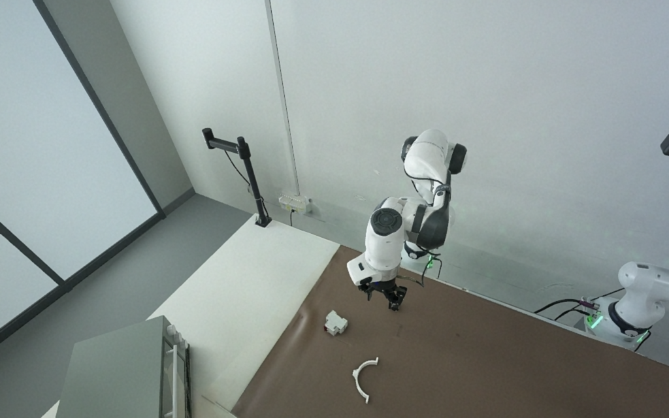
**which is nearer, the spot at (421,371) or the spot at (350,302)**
spot at (421,371)

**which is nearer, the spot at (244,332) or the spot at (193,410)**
spot at (193,410)

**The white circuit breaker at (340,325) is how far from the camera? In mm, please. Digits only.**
1165

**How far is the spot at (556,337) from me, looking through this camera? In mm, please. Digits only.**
1139

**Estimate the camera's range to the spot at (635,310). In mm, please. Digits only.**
1082

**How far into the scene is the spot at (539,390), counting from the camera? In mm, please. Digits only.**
1009

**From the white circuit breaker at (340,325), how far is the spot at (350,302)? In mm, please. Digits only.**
136

